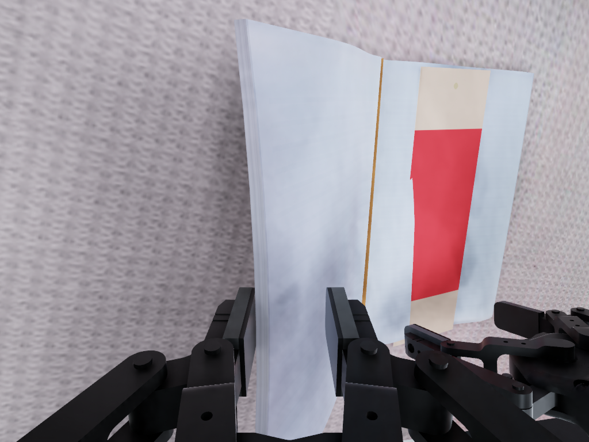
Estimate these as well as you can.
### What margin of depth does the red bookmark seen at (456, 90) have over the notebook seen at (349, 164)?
7 cm

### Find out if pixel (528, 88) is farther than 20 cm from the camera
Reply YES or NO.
YES

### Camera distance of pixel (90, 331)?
22 cm

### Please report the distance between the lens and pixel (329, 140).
17 cm

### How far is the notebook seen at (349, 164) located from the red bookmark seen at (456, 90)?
13 cm

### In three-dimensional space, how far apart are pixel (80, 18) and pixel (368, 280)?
23 cm

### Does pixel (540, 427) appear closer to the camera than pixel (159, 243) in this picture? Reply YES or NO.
YES

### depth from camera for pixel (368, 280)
29 cm

